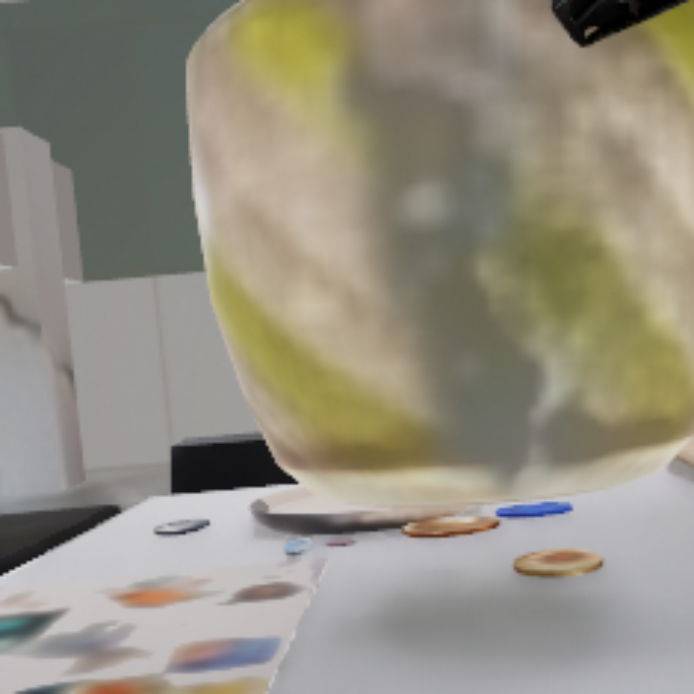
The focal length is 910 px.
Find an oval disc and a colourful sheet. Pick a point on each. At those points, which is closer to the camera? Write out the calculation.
Oval disc: at (580, 562), depth ≈ 36.9 cm
Colourful sheet: at (95, 674), depth ≈ 28.6 cm
Compare the depths: 28.6 < 36.9
Answer: colourful sheet
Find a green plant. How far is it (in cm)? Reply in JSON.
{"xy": [429, 181], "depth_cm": 22.9}
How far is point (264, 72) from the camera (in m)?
0.245
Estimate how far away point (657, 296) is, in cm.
24.7
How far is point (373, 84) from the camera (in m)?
0.230
